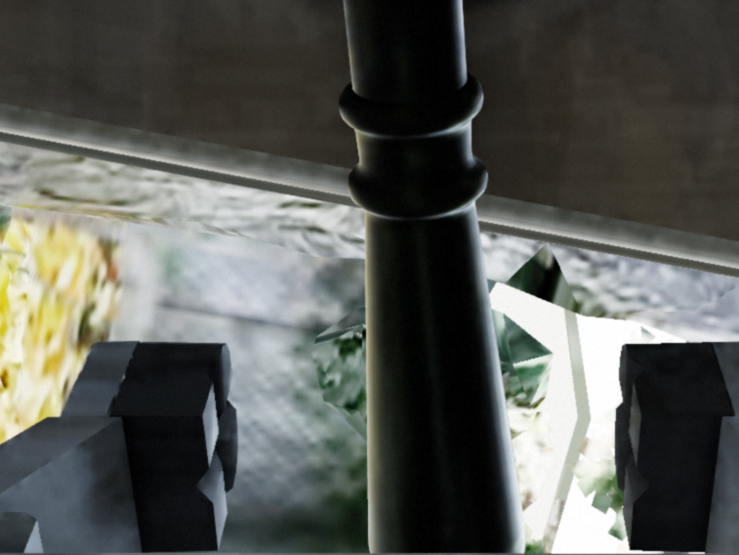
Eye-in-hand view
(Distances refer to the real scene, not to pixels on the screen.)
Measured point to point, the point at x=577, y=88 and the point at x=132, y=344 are 9 centimetres apart.
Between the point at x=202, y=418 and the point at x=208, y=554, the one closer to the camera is the point at x=208, y=554.
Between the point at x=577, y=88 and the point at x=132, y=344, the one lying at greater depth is the point at x=577, y=88.
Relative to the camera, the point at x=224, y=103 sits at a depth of 22 centimetres.
